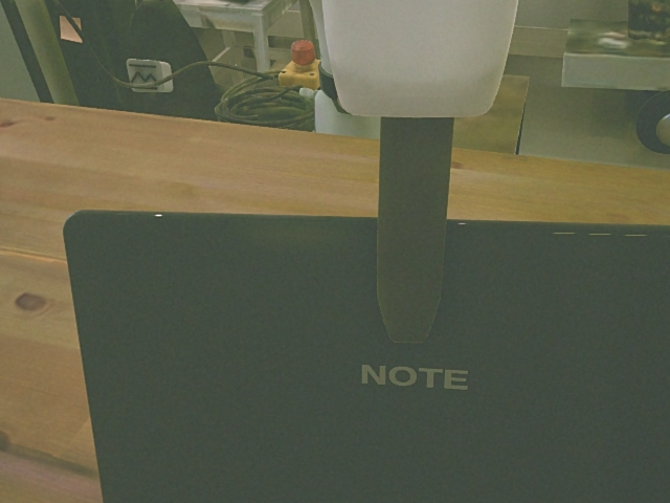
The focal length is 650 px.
I need to know: is the spot at (x=384, y=24) over 200 mm from the camera?
No

Please tell me the depth of the spot at (x=204, y=447) as seen from the camera.
~292 mm

Checking: how far is the spot at (x=354, y=491) from my camera right now?
~288 mm

What distance separates the spot at (x=29, y=149) from the camera?
~776 mm

What's the distance from my viewpoint to the spot at (x=522, y=452)?
~270 mm

The spot at (x=199, y=154) — depth?
~741 mm

In this picture, how far from the camera is the spot at (x=218, y=348)?
~275 mm

